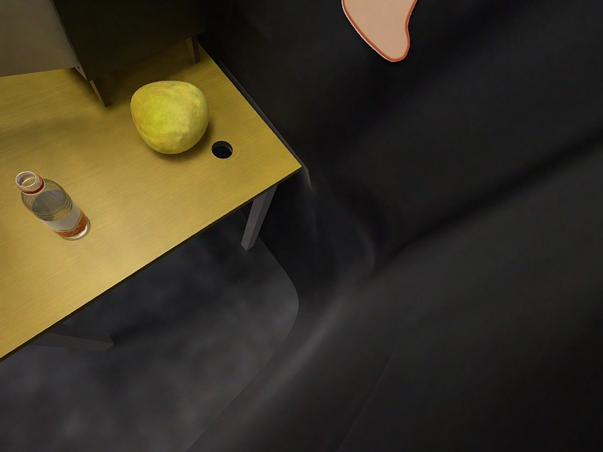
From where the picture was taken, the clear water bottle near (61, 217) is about 61.3 centimetres away.
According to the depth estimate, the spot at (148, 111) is 75.5 centimetres from the camera.
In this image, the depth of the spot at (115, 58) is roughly 73.3 centimetres.
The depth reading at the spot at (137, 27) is 71.3 centimetres.
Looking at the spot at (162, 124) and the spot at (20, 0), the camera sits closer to the spot at (20, 0).
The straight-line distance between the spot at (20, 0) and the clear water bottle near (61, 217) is 36.1 centimetres.
